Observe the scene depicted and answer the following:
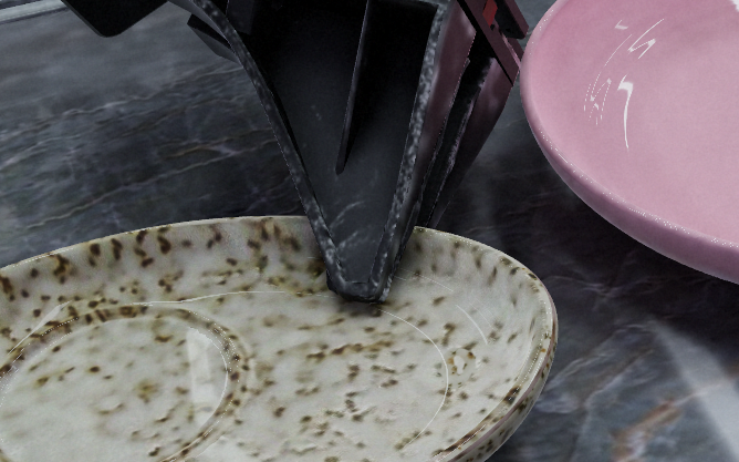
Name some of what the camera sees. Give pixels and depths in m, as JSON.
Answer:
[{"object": "speckled ceramic plate", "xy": [250, 394], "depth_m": 0.429}]

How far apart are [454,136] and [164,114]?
139 millimetres

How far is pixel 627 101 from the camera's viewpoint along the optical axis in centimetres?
53.5

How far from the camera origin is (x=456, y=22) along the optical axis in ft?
1.473

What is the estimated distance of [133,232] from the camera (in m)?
0.470

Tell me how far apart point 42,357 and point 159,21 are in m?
0.206

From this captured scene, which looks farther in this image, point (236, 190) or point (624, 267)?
point (236, 190)

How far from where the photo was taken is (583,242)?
19.30 inches

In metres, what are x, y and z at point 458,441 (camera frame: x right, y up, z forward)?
(0.020, -0.047, 0.383)

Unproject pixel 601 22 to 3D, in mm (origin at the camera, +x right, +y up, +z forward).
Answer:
(75, 67, 553)

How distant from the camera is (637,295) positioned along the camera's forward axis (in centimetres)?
46.8

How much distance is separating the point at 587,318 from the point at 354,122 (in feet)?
0.269

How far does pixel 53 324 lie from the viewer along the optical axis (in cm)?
46.2

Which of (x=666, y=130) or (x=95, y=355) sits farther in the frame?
(x=666, y=130)

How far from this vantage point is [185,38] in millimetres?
616

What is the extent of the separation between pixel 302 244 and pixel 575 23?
5.28 inches

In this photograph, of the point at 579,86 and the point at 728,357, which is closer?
the point at 728,357

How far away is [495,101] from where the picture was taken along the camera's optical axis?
0.487 metres
